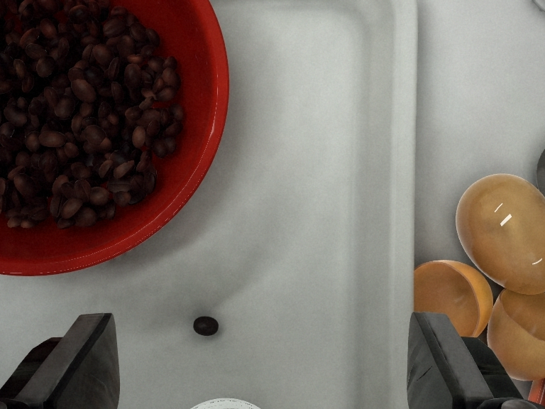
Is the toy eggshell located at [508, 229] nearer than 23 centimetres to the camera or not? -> no
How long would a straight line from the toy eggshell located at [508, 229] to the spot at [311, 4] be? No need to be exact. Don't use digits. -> fifteen centimetres
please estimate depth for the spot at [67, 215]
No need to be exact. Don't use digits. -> thirty centimetres
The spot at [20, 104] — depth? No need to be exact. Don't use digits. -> thirty-two centimetres
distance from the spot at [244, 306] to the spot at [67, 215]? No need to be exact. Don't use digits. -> ten centimetres
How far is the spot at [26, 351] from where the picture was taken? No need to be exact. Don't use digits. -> thirty-three centimetres
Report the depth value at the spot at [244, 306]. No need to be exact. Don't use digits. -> thirty-four centimetres
